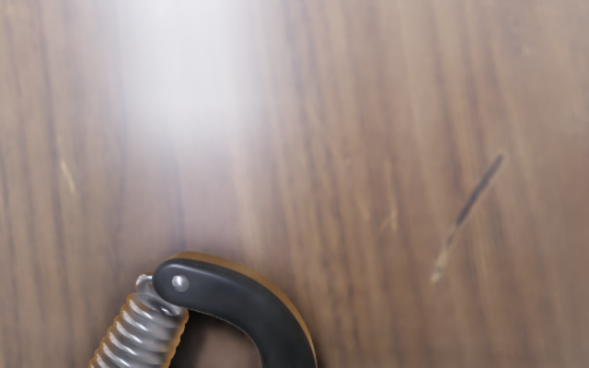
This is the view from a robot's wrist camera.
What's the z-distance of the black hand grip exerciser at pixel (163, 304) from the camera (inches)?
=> 5.4 in.
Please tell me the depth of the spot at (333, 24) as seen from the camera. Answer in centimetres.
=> 14.0 cm.
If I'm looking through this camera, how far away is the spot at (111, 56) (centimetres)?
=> 14.0 cm.
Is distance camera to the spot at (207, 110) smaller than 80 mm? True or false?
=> False.
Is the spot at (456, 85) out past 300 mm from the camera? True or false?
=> False.
